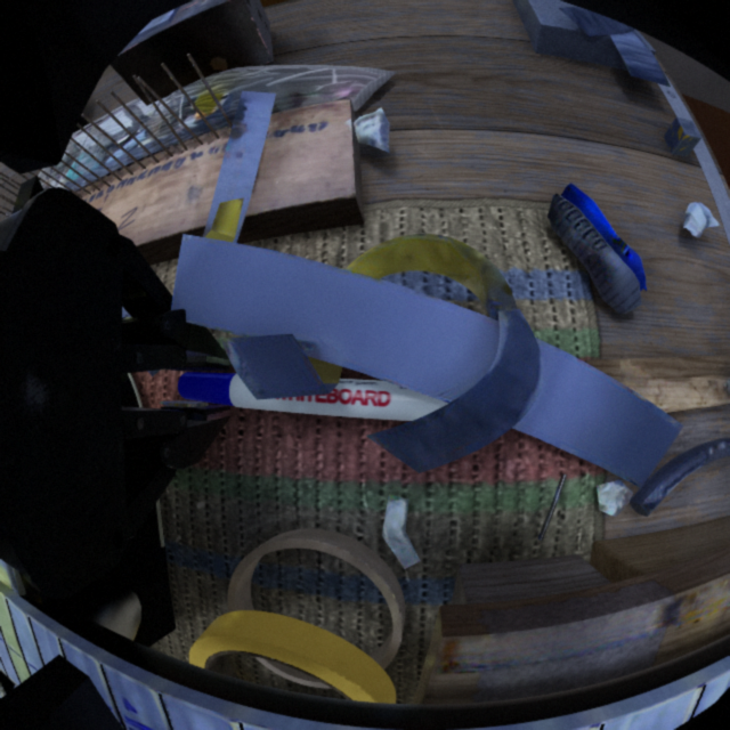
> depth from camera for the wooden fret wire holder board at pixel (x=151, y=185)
Roughly 17.3 centimetres
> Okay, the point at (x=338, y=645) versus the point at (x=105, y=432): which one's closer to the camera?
The point at (x=105, y=432)
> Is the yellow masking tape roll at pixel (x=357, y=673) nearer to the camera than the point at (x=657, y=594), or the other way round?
The point at (x=657, y=594)
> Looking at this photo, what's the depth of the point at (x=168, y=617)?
Roughly 14.2 centimetres
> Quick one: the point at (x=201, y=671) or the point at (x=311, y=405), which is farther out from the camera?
The point at (x=311, y=405)
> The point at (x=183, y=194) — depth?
Roughly 16.6 centimetres
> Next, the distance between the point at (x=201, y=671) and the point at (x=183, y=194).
Roughly 20.6 centimetres
